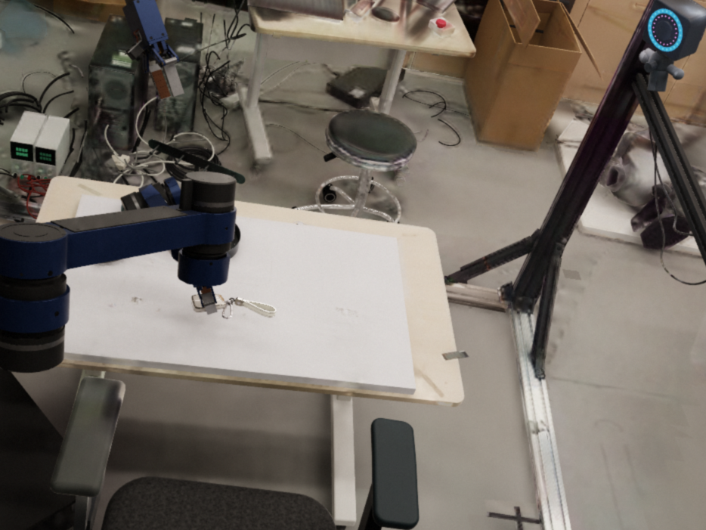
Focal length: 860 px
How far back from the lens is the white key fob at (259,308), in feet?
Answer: 6.1 feet
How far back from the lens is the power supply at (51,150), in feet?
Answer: 9.7 feet
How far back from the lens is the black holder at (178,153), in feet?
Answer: 6.6 feet
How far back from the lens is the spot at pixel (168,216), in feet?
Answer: 3.8 feet
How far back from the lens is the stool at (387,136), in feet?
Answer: 9.6 feet
